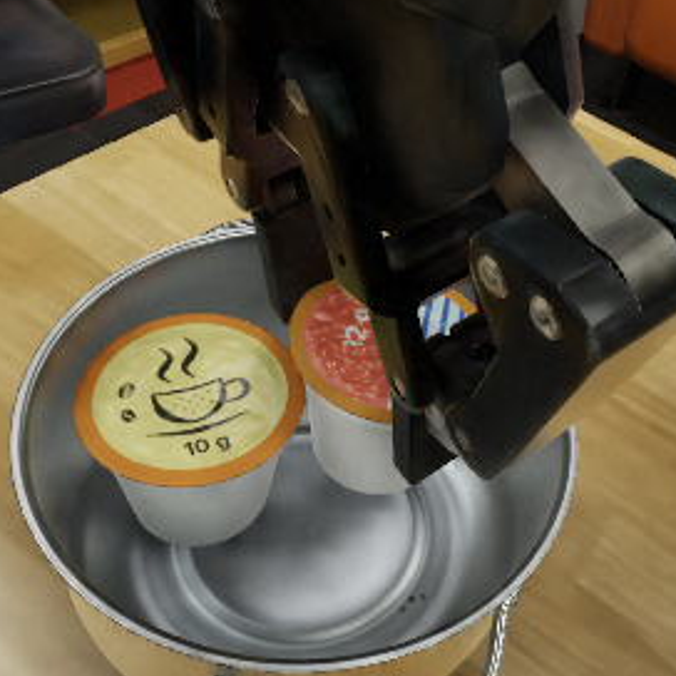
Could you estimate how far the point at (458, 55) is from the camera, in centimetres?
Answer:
9.3cm
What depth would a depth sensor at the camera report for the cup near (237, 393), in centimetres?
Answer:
20.2cm
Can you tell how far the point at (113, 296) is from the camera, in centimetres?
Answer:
21.0cm
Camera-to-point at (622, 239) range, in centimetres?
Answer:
9.3cm
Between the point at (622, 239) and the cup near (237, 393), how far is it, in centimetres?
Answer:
12.6cm
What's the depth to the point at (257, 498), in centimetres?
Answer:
21.6cm
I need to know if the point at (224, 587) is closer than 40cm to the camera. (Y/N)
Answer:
Y
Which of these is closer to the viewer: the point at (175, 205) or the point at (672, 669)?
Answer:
the point at (672, 669)
